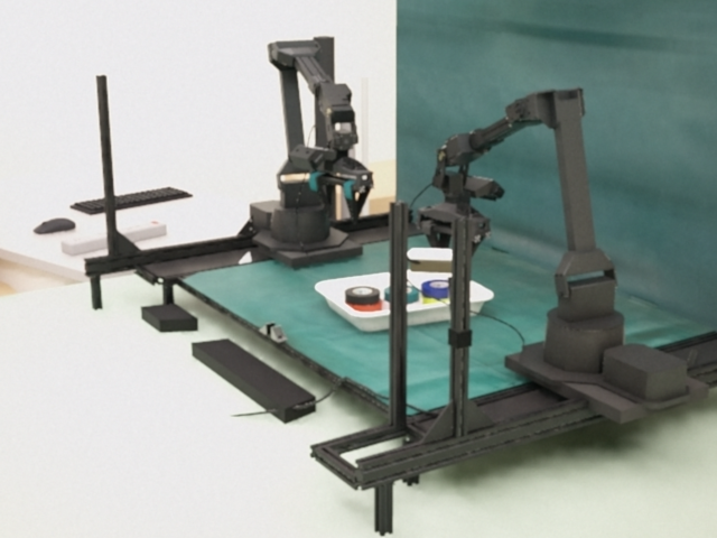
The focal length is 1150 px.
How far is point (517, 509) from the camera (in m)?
1.658
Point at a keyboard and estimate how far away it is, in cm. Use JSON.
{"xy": [155, 196], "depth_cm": 352.7}
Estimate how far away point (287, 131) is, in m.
2.588
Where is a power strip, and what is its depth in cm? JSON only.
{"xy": [87, 241], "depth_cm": 297.6}
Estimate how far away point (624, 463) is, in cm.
179.8
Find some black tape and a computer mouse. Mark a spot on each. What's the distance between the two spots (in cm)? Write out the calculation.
Black tape: pixel (356, 297), depth ≈ 219.1 cm
Computer mouse: pixel (52, 225), depth ≈ 316.6 cm
Gap in the image plane ≈ 85.5 cm
Depth gap = 316.6 − 219.1 = 97.5 cm
Distance = √(gap in the image plane² + depth gap²) = √(85.5² + 97.5²) = 129.7 cm
